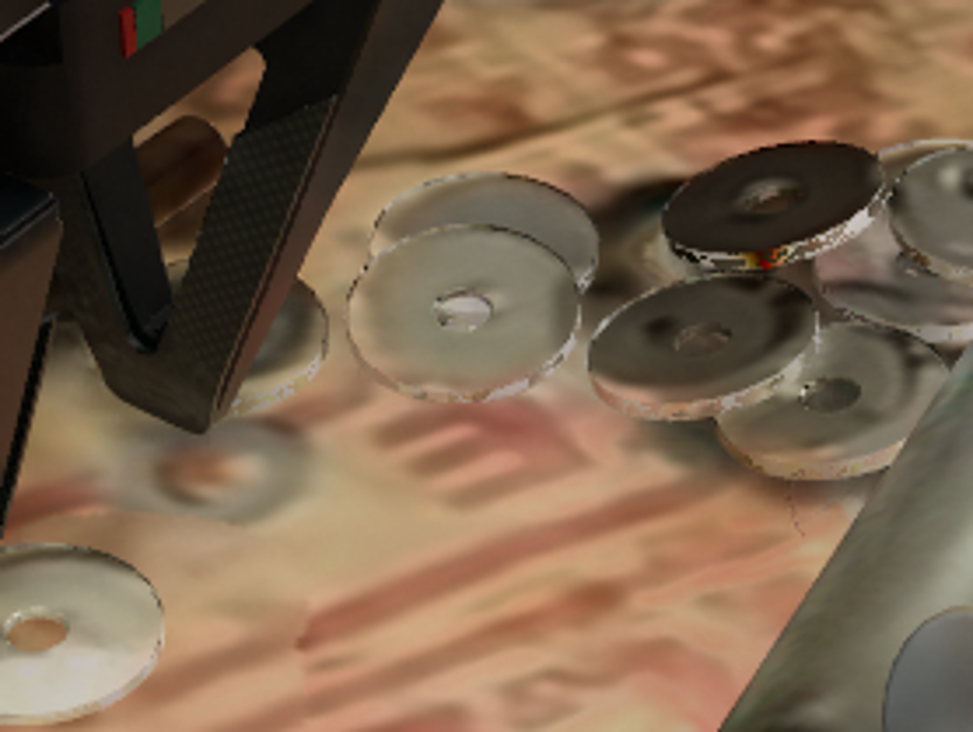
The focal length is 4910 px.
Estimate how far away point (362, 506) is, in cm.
56.7
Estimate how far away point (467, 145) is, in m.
0.628
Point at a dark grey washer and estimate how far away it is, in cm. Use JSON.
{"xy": [834, 173], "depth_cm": 61.2}
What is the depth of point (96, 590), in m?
0.552
